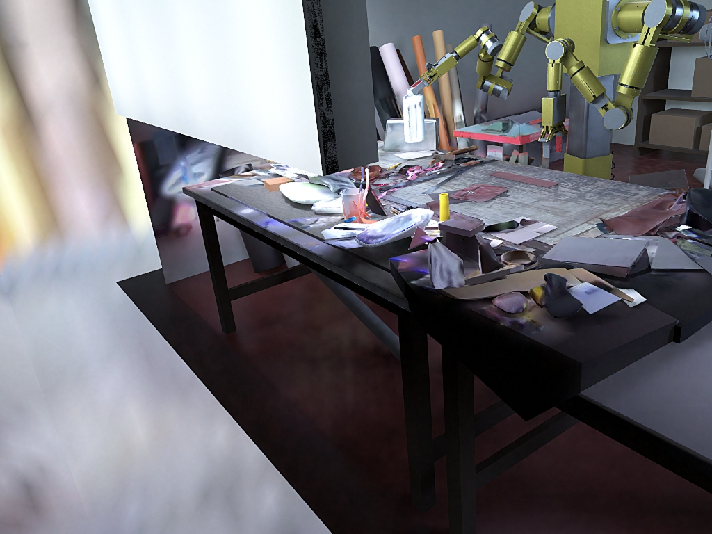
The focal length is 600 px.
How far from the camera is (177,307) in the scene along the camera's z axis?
337.5 cm

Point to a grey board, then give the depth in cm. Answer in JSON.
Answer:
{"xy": [585, 253], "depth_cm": 159.5}

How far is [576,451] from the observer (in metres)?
2.029

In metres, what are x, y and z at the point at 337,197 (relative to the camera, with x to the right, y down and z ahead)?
(-0.068, -0.258, 2.203)

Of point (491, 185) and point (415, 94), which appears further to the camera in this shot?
point (415, 94)

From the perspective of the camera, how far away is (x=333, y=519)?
1.855m

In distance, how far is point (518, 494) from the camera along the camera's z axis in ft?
6.169

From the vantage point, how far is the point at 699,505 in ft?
5.824

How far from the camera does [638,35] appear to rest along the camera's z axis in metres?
2.114

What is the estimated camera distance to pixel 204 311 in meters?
3.301

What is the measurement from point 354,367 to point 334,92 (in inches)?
61.43

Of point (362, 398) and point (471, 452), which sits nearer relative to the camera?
point (471, 452)

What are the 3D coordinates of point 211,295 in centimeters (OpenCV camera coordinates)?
(-84.7, 16.9, 348.0)

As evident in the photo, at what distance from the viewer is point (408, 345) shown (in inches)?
63.77

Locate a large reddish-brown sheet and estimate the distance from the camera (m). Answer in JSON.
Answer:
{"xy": [628, 223], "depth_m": 1.780}

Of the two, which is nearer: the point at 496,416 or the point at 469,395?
the point at 469,395

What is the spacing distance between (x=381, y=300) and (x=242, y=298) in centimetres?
186.4

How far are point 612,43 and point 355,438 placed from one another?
5.531 feet

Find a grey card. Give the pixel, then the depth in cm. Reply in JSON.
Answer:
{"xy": [664, 259], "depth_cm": 149.9}

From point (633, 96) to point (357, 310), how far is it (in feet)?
4.792
